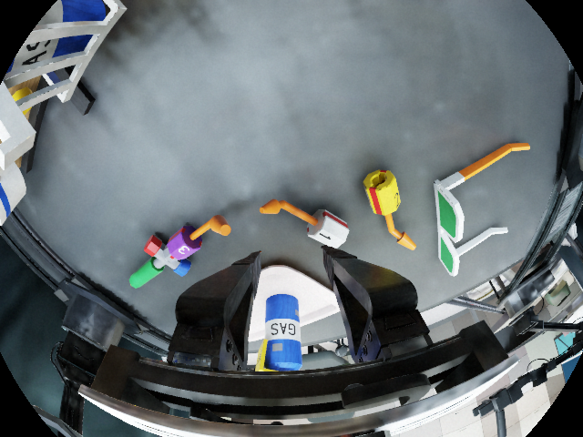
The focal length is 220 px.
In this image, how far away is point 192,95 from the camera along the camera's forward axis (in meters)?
0.12

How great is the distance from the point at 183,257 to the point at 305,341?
0.34 m

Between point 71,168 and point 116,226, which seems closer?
point 71,168

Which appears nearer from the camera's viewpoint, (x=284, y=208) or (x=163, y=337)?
(x=284, y=208)

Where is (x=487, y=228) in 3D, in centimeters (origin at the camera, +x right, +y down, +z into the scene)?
(26.6, 1.3, 21.5)

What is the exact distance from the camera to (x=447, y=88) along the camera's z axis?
4.56 inches

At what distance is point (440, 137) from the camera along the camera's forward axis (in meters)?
0.14

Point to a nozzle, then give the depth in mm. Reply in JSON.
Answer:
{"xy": [188, 237], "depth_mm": 182}

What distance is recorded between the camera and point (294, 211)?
0.17 meters

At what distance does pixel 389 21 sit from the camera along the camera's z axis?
0.295 feet

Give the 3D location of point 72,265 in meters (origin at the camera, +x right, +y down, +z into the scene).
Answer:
(-0.379, 0.081, 0.241)

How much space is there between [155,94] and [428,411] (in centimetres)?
19.8

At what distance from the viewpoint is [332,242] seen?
0.587 ft

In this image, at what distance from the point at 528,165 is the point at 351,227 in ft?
0.82

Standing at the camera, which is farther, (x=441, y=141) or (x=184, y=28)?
(x=441, y=141)

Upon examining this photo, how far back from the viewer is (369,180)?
158 mm

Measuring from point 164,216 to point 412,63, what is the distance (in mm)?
240

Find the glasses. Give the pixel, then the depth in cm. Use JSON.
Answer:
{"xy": [446, 217], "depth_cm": 17.0}

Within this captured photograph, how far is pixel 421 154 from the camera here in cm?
15.3
